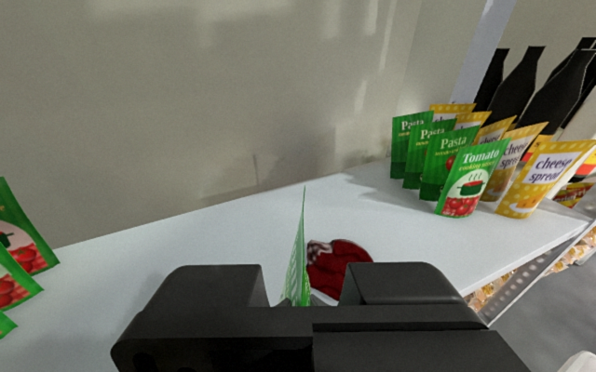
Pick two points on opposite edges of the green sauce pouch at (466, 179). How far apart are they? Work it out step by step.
Physical size ≈ 14.7 cm
Endpoints: (448, 217), (485, 143)
Apparent size = sqrt((485 - 448)^2 + (217 - 143)^2) = 83 px
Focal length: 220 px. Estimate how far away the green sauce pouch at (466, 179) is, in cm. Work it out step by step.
Distance from the camera = focal length * physical size / apparent size = 220 * 14.7 / 83 = 39.0 cm
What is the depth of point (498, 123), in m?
0.430
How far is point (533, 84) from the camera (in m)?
0.512
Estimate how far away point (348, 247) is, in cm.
35.3
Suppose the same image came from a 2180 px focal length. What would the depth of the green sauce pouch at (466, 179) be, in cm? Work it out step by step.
Distance from the camera = focal length * physical size / apparent size = 2180 * 14.7 / 83 = 386.1 cm
